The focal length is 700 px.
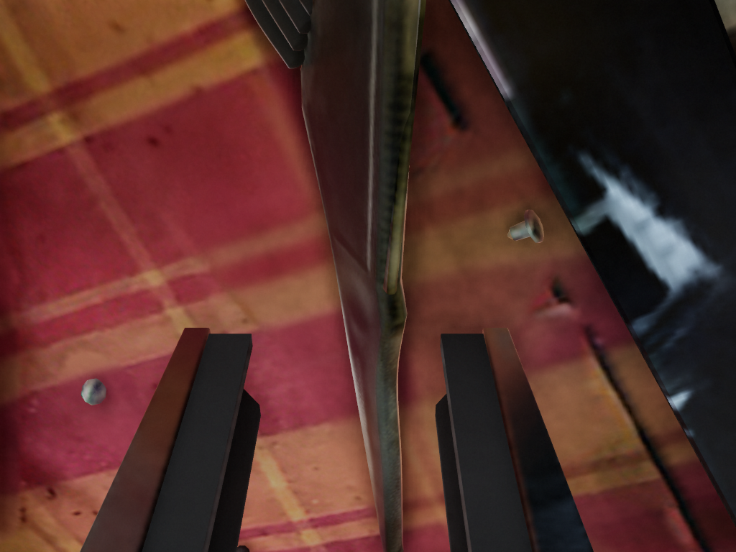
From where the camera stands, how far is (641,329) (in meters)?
0.099

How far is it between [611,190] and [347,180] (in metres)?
0.040

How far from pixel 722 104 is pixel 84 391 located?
0.140 meters

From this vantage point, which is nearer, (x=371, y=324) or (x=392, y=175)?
(x=392, y=175)

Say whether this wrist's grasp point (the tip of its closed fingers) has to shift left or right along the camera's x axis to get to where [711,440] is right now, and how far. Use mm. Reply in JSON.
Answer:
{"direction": "right", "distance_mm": 57}

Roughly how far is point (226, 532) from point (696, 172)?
84 millimetres

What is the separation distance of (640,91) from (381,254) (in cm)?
4.4

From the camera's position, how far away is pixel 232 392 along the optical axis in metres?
0.111

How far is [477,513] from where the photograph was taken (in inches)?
3.60

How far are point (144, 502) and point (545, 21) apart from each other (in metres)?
0.078

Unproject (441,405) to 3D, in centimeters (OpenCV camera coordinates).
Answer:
(1.4, 2.4, 13.1)

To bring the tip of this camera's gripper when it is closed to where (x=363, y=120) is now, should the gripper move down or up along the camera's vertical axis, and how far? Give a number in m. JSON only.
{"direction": "up", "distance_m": 0.040}

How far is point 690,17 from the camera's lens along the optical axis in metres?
0.078

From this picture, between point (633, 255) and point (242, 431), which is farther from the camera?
point (242, 431)

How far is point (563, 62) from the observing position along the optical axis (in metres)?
0.082

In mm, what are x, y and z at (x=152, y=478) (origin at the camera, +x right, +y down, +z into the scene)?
(-29, 28, 95)

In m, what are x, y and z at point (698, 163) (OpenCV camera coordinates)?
(0.041, -0.014, 0.086)

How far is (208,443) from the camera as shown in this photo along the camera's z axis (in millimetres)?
102

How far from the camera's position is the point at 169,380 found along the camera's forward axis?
0.112m

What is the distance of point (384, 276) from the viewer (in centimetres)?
11.3

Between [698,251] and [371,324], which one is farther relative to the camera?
[371,324]

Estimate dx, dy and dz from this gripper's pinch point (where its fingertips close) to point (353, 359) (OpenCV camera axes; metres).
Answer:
(0.001, -0.001, 0.014)

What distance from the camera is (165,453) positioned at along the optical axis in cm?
9.9

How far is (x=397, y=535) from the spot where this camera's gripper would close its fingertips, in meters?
0.064

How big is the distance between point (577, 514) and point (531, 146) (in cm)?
4.8
